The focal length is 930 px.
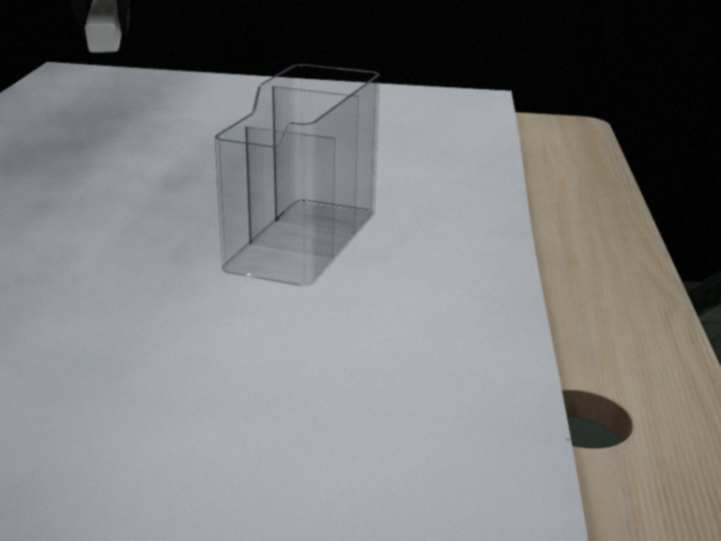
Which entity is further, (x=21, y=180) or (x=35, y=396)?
(x=21, y=180)

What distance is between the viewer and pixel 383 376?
0.463m

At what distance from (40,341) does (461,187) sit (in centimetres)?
34.4

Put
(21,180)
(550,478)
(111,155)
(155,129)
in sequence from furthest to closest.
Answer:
1. (155,129)
2. (111,155)
3. (21,180)
4. (550,478)

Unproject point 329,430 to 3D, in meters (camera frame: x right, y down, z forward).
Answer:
(-0.014, 0.073, 0.421)

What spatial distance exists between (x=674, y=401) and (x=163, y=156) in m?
0.448

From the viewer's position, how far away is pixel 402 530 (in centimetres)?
36.3

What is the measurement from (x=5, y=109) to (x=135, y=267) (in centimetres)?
36.7

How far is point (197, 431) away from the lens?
1.372 feet

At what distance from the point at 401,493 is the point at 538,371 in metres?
0.121

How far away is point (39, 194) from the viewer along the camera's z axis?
67.0 centimetres

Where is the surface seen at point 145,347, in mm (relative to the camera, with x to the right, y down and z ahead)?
(-112, 40, 483)

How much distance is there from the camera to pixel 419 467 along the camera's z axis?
39.9 centimetres

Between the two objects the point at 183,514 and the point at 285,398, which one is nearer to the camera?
the point at 183,514

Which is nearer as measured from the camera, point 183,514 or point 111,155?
point 183,514

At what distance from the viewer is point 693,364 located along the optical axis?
0.523 meters

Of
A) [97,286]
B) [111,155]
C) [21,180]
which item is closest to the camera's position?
[97,286]

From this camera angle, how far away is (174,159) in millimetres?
746

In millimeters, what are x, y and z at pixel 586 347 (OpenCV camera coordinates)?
(131, 45, 536)

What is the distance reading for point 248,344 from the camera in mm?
488

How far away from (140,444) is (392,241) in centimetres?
25.4

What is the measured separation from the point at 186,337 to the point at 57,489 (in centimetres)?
12.9

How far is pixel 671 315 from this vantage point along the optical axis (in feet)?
1.887
